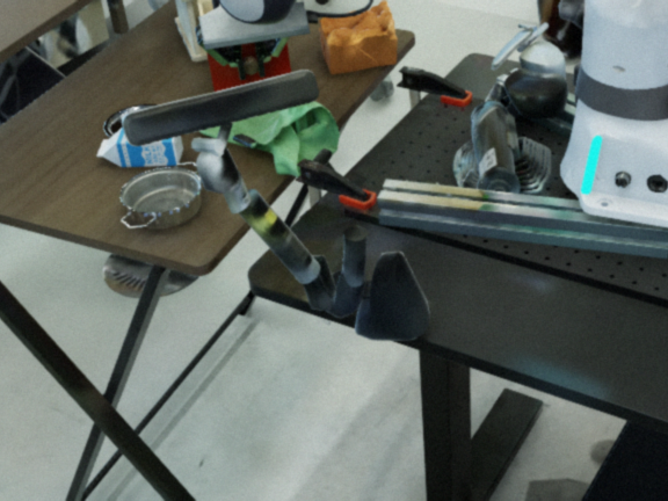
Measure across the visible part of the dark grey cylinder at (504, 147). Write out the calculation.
Actual span ~ 11.0 cm
Edges: (466, 143), (550, 152)
Span in pixels = sqrt((550 - 466)**2 + (152 - 143)**2) = 84 px
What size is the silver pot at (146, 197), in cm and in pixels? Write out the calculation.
Actual span ~ 9.9 cm
Edges: (124, 205), (200, 190)
Span in pixels = sqrt((200 - 124)**2 + (205 - 190)**2) = 77 px
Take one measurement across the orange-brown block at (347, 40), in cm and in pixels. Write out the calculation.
Actual span ~ 11.6 cm
Edges: (321, 45), (395, 31)
Span in pixels = sqrt((395 - 321)**2 + (45 - 31)**2) = 75 px
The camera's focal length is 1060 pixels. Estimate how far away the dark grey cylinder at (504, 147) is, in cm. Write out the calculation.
Distance from the camera = focal length * actual span / span in pixels = 1060 * 11.0 / 84 = 138.8 cm
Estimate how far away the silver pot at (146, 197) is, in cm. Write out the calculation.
Distance from the camera = focal length * actual span / span in pixels = 1060 * 9.9 / 77 = 136.3 cm
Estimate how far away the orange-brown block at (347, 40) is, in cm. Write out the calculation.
Distance from the camera = focal length * actual span / span in pixels = 1060 * 11.6 / 75 = 163.9 cm
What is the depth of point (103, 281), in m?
2.33
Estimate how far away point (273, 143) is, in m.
1.39
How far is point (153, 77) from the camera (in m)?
1.60
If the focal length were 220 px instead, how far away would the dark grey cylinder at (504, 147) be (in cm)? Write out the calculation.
Distance from the camera = focal length * actual span / span in pixels = 220 * 11.0 / 84 = 28.8 cm
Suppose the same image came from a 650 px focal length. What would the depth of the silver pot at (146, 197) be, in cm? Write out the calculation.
Distance from the camera = focal length * actual span / span in pixels = 650 * 9.9 / 77 = 83.6 cm
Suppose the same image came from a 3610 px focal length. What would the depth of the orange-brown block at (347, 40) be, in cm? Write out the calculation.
Distance from the camera = focal length * actual span / span in pixels = 3610 * 11.6 / 75 = 558.3 cm
